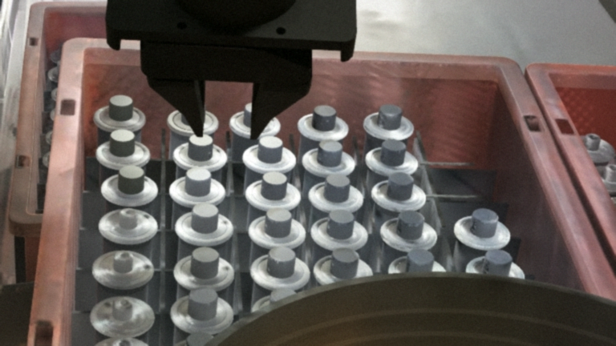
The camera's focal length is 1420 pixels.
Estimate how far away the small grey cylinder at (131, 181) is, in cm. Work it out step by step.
Real size ≈ 1.7 cm
Opposite edges: (131, 165), (131, 194)
Size in the image = 194 − 165 = 29 px
Distance from the camera = focal length × real size / size in the image = 1420 × 1.7 / 29 = 83.2 cm
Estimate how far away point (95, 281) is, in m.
0.785
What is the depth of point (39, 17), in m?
1.338
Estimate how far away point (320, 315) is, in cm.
46.0
